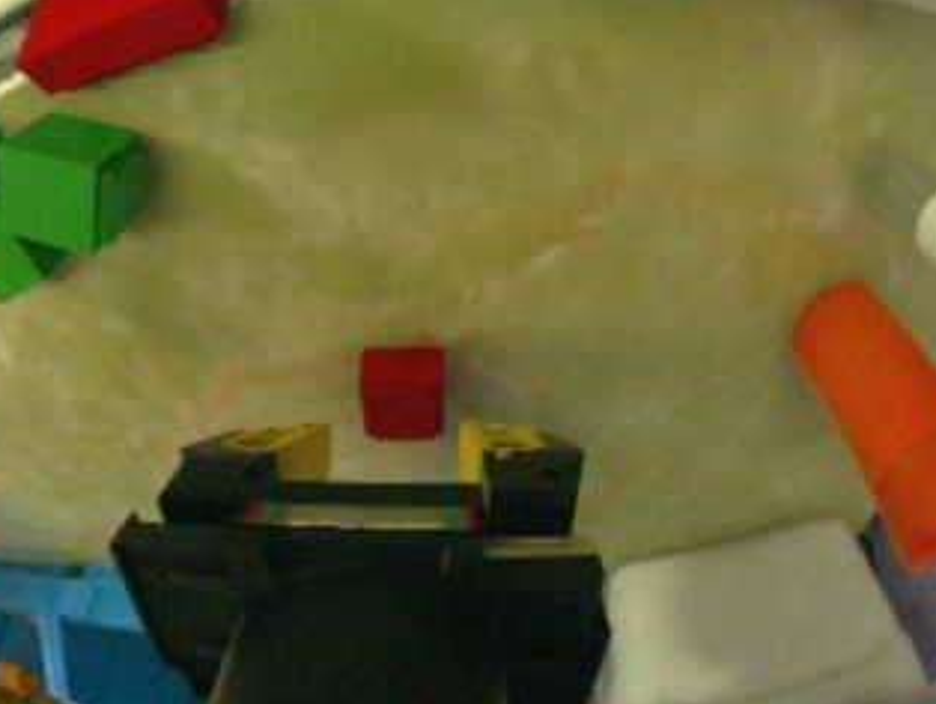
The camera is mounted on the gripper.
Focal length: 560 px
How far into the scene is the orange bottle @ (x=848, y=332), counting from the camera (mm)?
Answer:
approximately 178 mm
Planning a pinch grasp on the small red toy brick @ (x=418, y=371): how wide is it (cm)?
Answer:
approximately 3 cm
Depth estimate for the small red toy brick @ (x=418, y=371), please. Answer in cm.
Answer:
approximately 21 cm
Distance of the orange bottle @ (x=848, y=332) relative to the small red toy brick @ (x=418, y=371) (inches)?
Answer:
approximately 7 in
